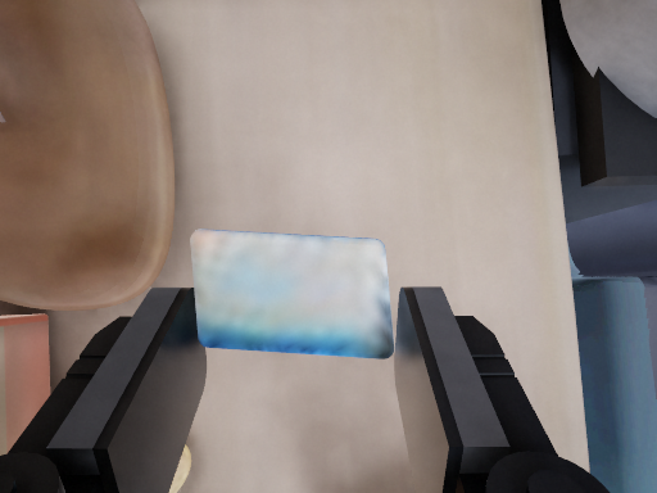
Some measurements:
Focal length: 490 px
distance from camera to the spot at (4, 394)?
0.185 m
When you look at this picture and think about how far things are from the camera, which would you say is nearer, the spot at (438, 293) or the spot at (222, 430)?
the spot at (438, 293)
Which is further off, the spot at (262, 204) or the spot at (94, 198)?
the spot at (262, 204)
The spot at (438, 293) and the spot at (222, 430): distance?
0.164 m
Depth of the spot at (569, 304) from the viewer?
0.216 m
